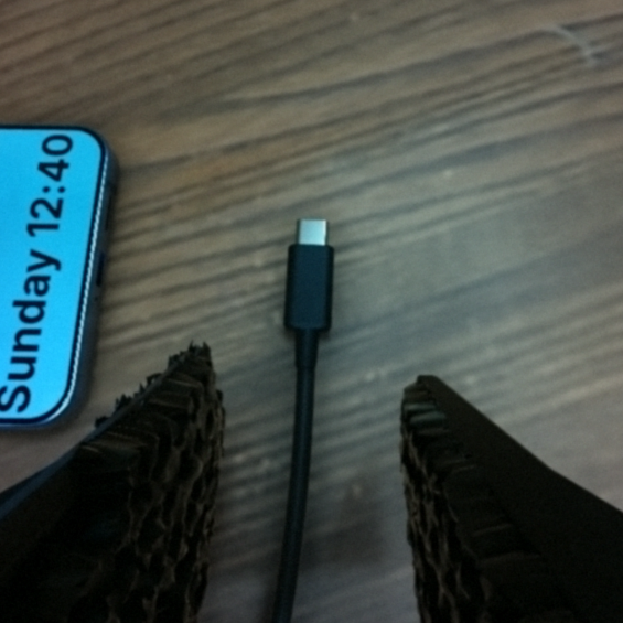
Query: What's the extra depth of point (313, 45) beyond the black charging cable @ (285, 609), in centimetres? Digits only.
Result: 4.0
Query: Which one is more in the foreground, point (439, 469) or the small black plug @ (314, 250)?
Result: point (439, 469)
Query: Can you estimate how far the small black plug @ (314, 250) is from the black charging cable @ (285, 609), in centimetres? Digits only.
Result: 7.8
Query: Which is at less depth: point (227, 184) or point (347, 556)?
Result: point (347, 556)
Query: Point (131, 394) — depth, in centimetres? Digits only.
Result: 13.4
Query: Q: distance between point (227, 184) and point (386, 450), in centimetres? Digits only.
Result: 7.9
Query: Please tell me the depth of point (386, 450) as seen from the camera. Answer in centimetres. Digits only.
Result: 12.8
